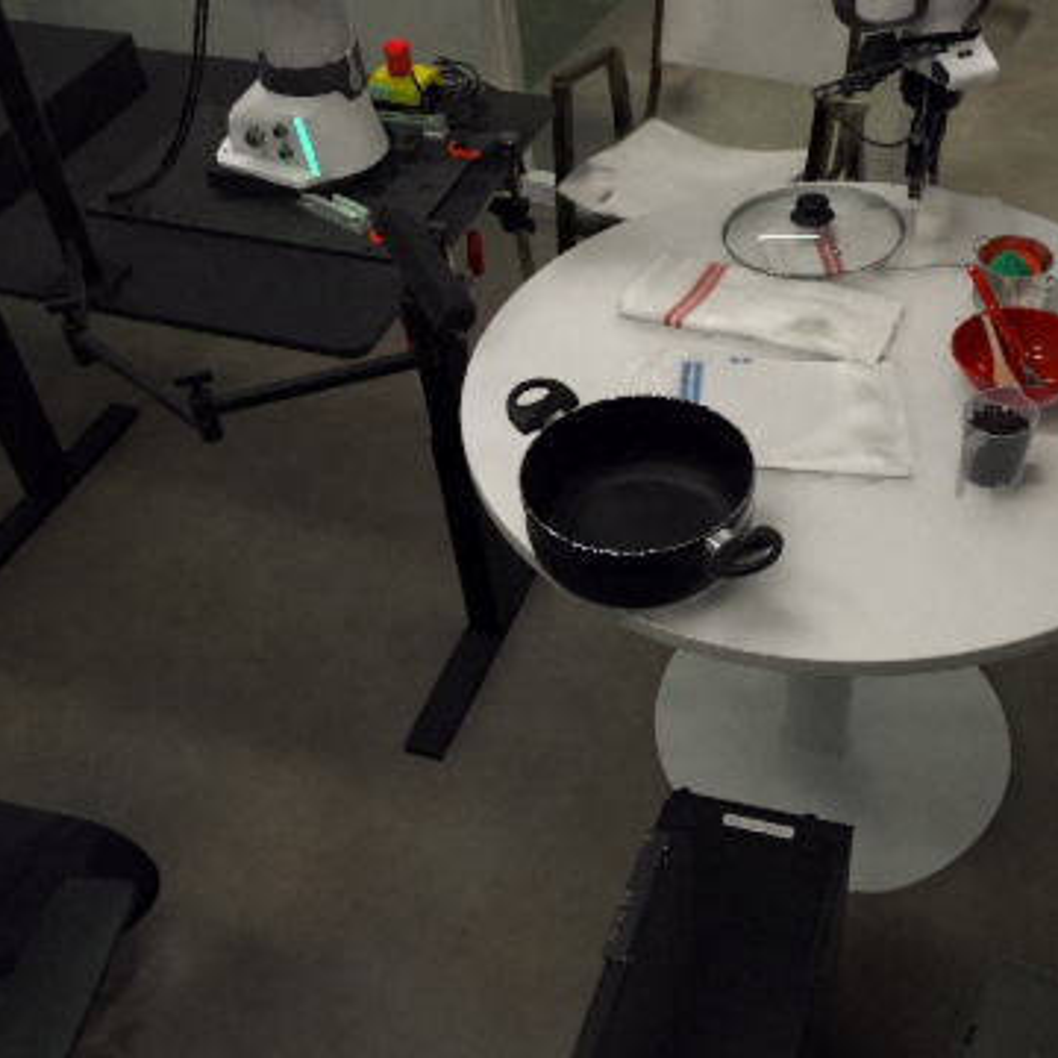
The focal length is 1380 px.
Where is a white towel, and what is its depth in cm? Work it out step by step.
Location: (721, 292)
Edges: (632, 282), (890, 333)
Size in pixels = √((890 − 632)² + (333 − 282)²) = 263 px
True size ≈ 34.6 cm
Distance = focal length × true size ÷ size in pixels = 1380 × 34.6 ÷ 263 = 181.6 cm
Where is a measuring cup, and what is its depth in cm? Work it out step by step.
Location: (988, 465)
Edges: (994, 490), (1002, 385)
Size in pixels = √((1002 − 994)² + (490 − 385)²) = 105 px
True size ≈ 11.6 cm
Distance = focal length × true size ÷ size in pixels = 1380 × 11.6 ÷ 105 = 152.5 cm
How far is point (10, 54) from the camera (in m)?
1.467
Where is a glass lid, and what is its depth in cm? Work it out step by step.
Location: (765, 236)
Edges: (723, 233), (905, 233)
Size in pixels = 905 − 723 = 182 px
True size ≈ 24.1 cm
Distance = focal length × true size ÷ size in pixels = 1380 × 24.1 ÷ 182 = 182.7 cm
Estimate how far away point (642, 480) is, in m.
1.549
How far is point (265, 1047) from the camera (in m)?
1.842
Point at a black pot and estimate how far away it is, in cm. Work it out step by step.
Location: (636, 465)
Edges: (523, 505), (755, 467)
Size in pixels = √((755 − 523)² + (505 − 467)²) = 235 px
True size ≈ 24.9 cm
Distance = focal length × true size ÷ size in pixels = 1380 × 24.9 ÷ 235 = 146.2 cm
